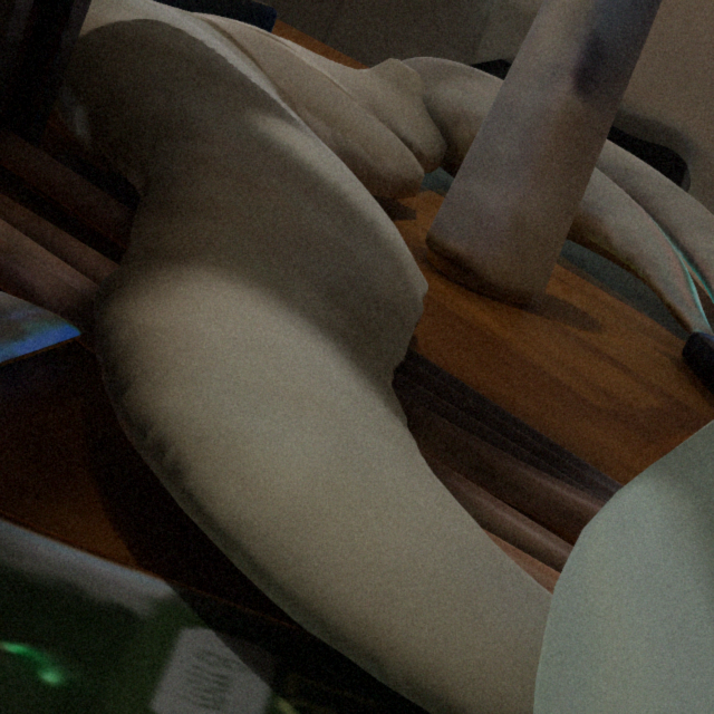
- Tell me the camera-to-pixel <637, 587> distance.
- Approx. 10.8 cm.
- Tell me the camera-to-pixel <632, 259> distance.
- Approx. 53.8 cm.
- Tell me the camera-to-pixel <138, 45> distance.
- Approx. 36.8 cm.
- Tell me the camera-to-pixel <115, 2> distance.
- Approx. 40.3 cm.
